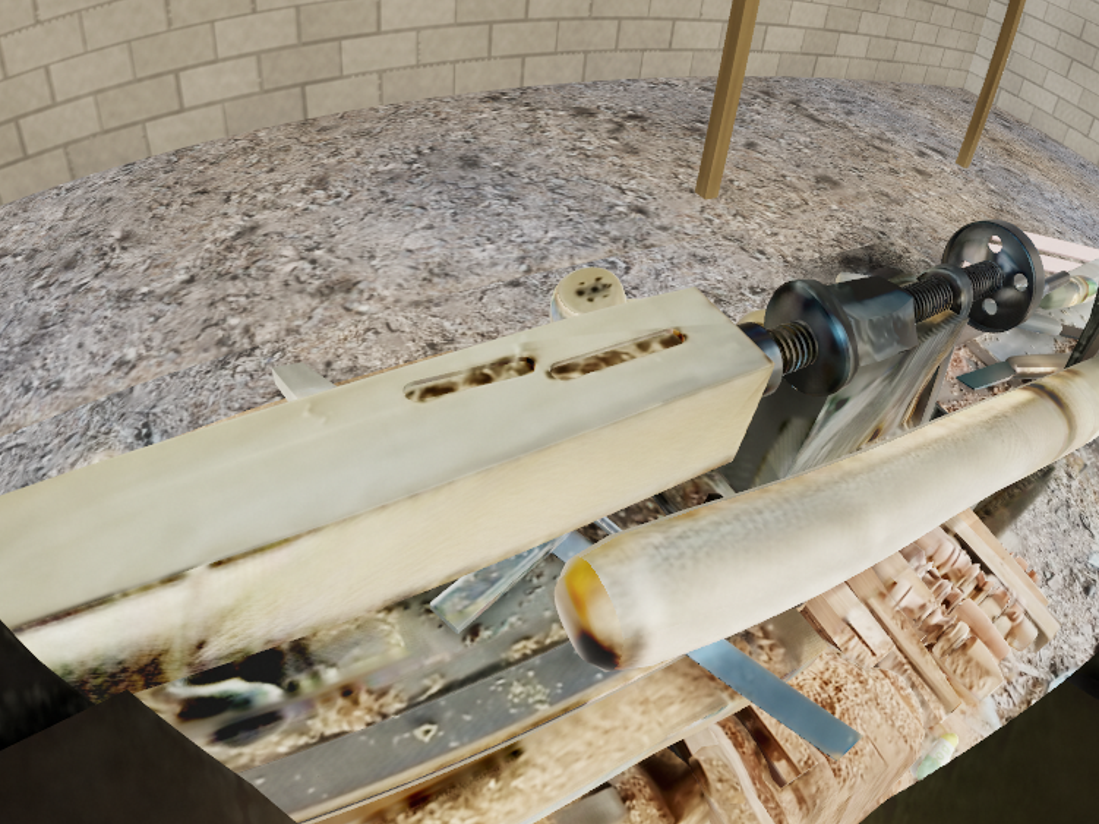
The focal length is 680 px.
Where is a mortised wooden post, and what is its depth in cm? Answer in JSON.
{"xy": [274, 512], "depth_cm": 22.9}
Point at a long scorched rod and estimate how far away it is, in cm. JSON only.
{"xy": [637, 613], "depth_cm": 13.1}
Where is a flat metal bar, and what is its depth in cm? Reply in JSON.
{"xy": [827, 729], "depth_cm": 37.5}
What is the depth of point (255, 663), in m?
0.377
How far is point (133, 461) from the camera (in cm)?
23.6
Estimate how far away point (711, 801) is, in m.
0.768
